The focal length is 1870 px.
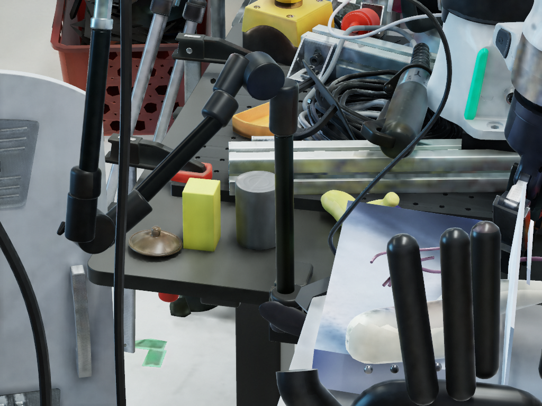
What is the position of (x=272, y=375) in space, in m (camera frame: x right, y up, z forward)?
(0.002, -0.190, 2.056)

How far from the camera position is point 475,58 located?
1.795 meters

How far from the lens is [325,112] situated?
189.4 centimetres

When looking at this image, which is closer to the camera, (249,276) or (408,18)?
(249,276)

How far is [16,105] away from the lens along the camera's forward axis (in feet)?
5.693

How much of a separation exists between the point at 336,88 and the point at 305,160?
17.2cm

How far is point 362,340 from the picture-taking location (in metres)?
1.287

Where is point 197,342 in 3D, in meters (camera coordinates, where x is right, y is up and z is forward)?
(-0.115, -0.219, 2.925)

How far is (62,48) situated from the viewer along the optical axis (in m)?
3.407

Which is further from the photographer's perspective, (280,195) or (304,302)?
(280,195)

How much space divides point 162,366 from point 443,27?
45.55 inches

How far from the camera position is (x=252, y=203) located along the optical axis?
1.723m

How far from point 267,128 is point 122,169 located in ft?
3.832

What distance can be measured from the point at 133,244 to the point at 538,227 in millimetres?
373

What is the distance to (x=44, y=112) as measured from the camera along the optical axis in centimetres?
174.4

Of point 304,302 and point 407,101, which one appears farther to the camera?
point 407,101

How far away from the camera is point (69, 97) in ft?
5.717
